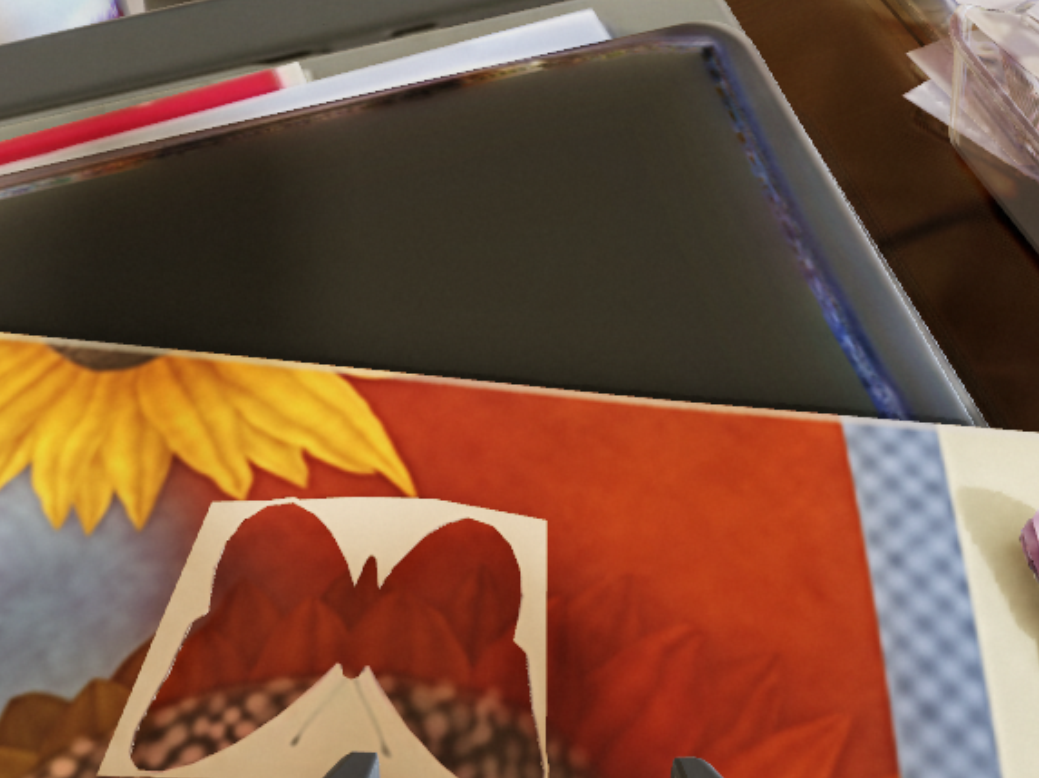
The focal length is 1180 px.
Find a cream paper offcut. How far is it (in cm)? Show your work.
Location: (292, 757)
Endpoints: (160, 627), (545, 663)
Size in the image = √((545 - 160)² + (663 - 627)²) = 387 px
Physical size ≈ 5.5 cm
Distance from the camera = focal length × physical size / size in the image = 1180 × 5.5 / 387 = 16.8 cm
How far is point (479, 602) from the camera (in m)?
0.17
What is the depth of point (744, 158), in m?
0.24
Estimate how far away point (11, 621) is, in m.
0.17
